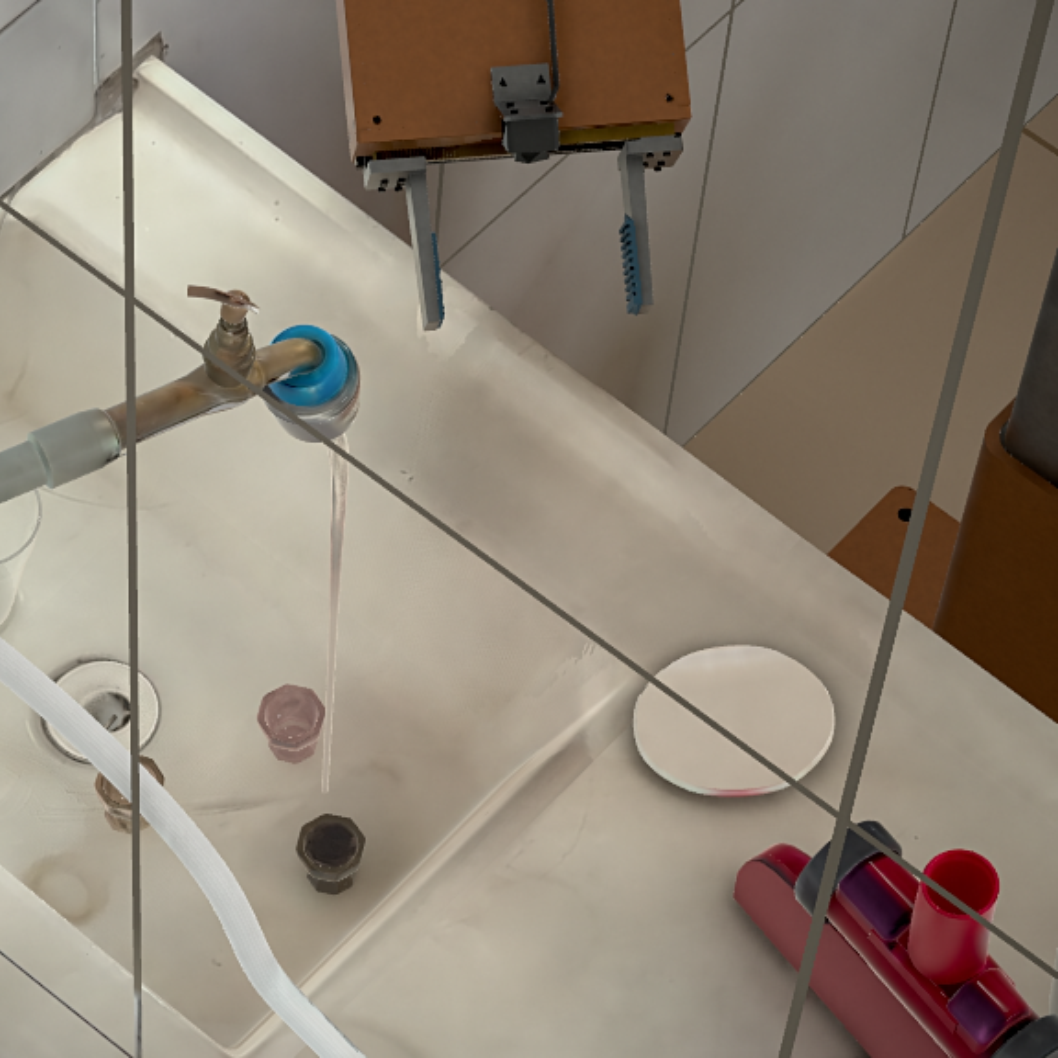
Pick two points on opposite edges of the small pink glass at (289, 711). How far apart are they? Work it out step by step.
Real size ≈ 3.9 cm
Endpoints: (278, 688), (310, 752)
Size in pixels = sqrt((310 - 278)^2 + (752 - 688)^2) = 72 px
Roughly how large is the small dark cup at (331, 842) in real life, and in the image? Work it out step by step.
Real size ≈ 4.1 cm
Endpoints: (319, 890), (338, 815)
Size in pixels = sqrt((338 - 319)^2 + (890 - 815)^2) = 77 px
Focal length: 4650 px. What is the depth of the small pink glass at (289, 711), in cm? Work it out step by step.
Depth = focal length * real size / size in pixels = 4650 * 3.9 / 72 = 251.9 cm
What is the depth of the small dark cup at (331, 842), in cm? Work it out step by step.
Depth = focal length * real size / size in pixels = 4650 * 4.1 / 77 = 247.6 cm
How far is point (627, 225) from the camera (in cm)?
217.4
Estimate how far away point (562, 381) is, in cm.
242.2
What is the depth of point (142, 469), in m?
2.506
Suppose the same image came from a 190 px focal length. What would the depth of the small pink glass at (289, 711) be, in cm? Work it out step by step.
Depth = focal length * real size / size in pixels = 190 * 3.9 / 72 = 10.3 cm
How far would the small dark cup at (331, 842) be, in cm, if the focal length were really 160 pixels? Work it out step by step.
Depth = focal length * real size / size in pixels = 160 * 4.1 / 77 = 8.5 cm
